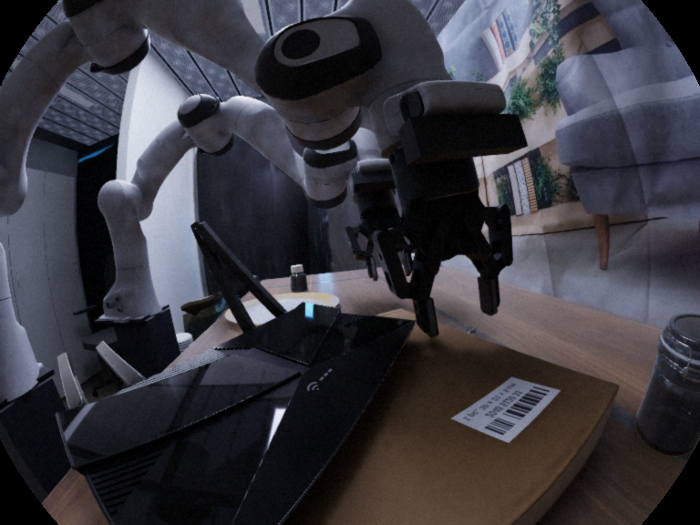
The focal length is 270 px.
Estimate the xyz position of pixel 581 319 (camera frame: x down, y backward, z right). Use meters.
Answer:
(0.095, -0.327, 0.387)

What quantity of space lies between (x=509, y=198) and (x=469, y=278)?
0.280 meters

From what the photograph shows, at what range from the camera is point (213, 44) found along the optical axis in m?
0.231

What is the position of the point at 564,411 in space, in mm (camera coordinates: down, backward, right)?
(85, -103, 122)

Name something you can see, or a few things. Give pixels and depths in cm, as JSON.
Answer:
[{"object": "black router", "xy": [248, 413], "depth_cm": 10.8}]

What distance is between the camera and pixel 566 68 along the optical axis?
0.273m

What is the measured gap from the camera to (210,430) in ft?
0.307

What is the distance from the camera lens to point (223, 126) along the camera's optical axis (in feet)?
1.957

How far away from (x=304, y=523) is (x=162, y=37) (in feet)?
1.560

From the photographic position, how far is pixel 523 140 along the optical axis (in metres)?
0.152

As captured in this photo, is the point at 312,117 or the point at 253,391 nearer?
the point at 253,391

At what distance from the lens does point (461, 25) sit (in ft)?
1.764

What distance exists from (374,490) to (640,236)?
20.23 inches

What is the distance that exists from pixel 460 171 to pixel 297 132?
183mm

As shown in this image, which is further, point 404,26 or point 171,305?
point 171,305

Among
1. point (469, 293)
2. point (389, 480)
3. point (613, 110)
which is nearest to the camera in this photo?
point (389, 480)

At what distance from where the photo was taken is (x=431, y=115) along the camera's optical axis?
14.3 cm

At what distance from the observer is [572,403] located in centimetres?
10.6
